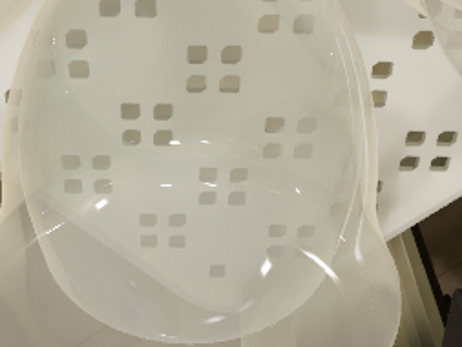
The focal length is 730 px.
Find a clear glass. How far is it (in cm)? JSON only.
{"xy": [125, 183], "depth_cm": 8.6}
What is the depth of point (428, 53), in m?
0.170
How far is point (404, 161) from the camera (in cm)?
22.5
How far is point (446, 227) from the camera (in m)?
1.297
